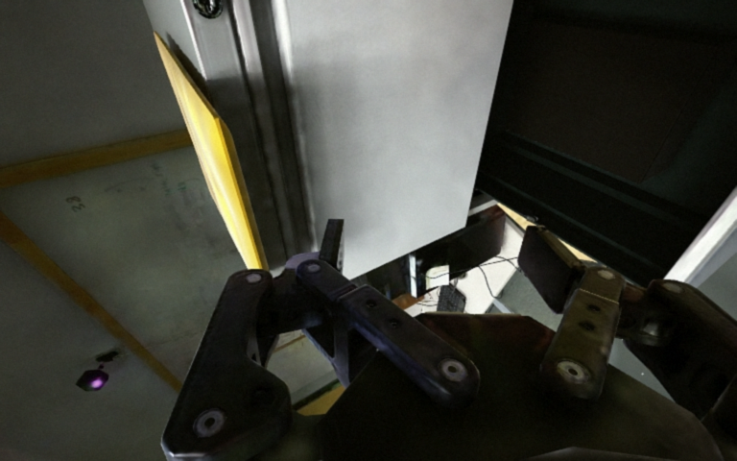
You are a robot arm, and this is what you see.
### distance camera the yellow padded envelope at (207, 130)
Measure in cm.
21.8 cm

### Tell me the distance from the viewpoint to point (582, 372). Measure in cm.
7.3 cm

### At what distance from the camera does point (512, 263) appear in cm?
122.3 cm

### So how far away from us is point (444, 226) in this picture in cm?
52.9 cm

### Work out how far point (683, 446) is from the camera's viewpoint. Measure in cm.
6.6 cm

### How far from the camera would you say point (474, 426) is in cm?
6.8 cm

